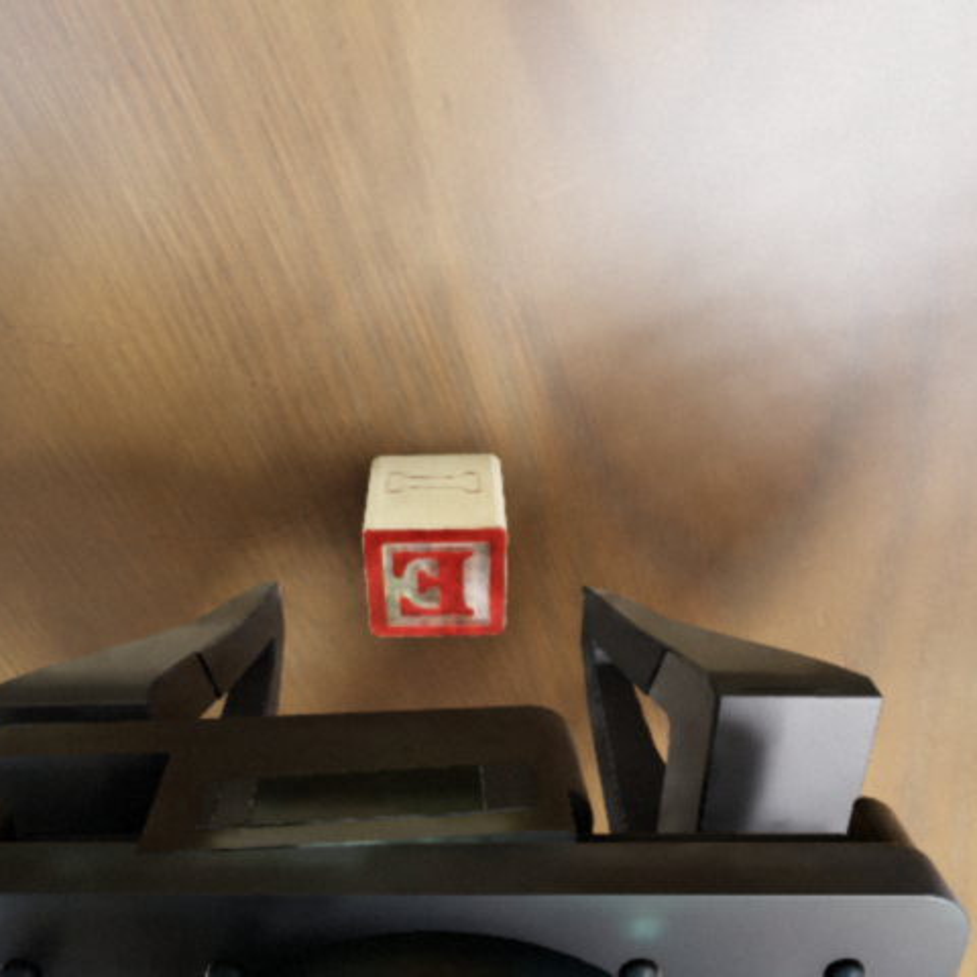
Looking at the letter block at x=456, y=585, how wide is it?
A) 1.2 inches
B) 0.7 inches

A

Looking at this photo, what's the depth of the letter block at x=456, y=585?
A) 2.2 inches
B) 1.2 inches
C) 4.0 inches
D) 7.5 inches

D

